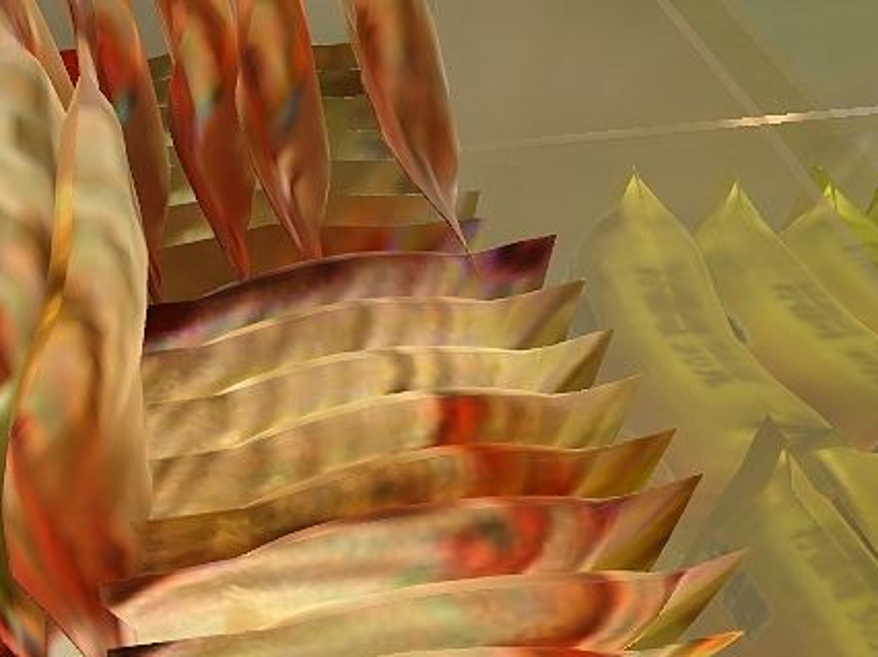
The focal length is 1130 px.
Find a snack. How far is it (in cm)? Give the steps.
Position in the image: (108, 480)
Endpoints: (77, 6), (77, 648)
Span in pixels = 648 - 6 = 642 px
Real span ~ 11.6 cm
Depth = focal length * real span / span in pixels = 1130 * 11.6 / 642 = 20.4 cm
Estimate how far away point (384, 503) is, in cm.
23.0
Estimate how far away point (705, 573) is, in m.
0.22
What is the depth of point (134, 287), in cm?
18.4
